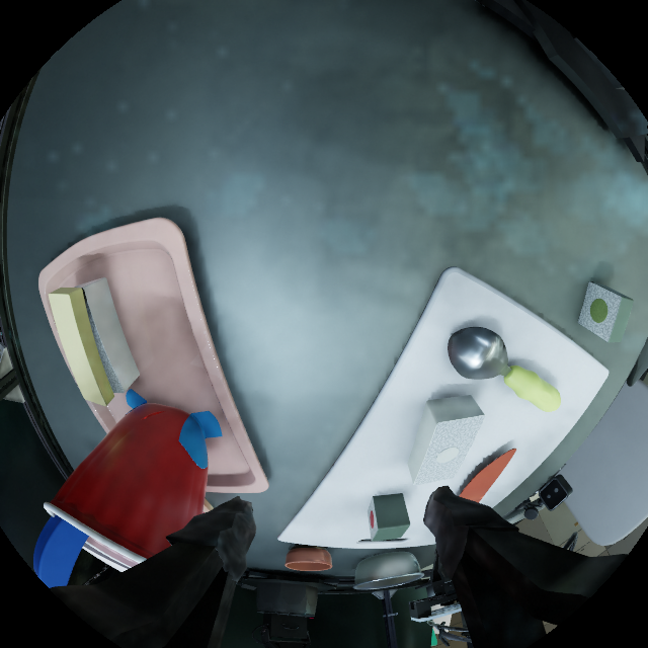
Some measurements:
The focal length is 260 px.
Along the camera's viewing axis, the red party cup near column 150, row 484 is 0.094 metres out.
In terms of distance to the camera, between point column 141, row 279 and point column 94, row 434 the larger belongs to point column 94, row 434.
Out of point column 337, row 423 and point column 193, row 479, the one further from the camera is point column 337, row 423.
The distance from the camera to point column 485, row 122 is 0.093 metres.
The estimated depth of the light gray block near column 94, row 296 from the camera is 0.110 metres.
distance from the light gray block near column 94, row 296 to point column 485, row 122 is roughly 0.239 metres
